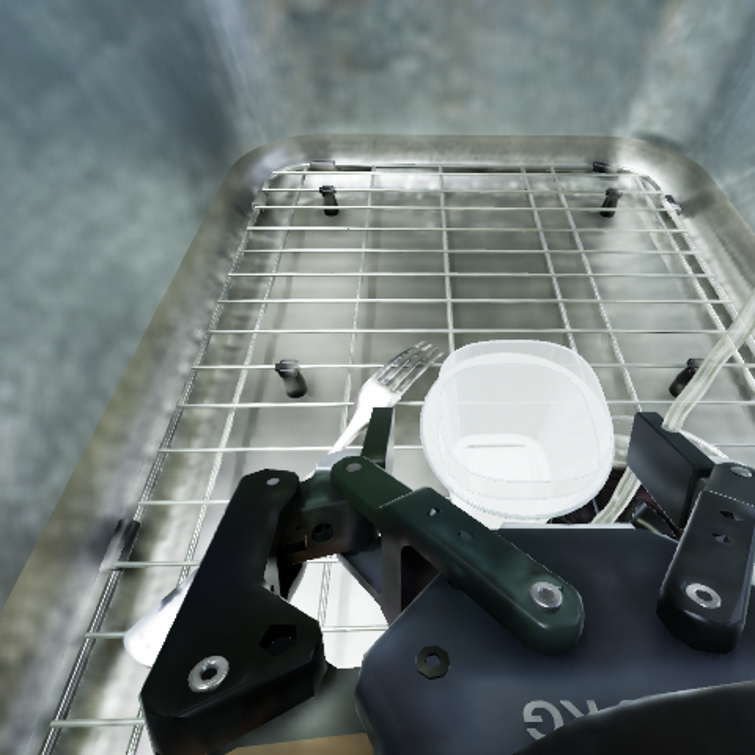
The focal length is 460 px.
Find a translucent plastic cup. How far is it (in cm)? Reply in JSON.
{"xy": [535, 384], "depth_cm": 20.5}
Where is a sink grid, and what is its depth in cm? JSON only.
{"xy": [120, 548], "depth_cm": 19.5}
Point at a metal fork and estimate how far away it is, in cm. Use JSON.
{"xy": [364, 403], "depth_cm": 23.3}
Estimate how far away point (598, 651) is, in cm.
7.0
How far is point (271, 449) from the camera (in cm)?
22.6
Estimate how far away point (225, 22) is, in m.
0.33
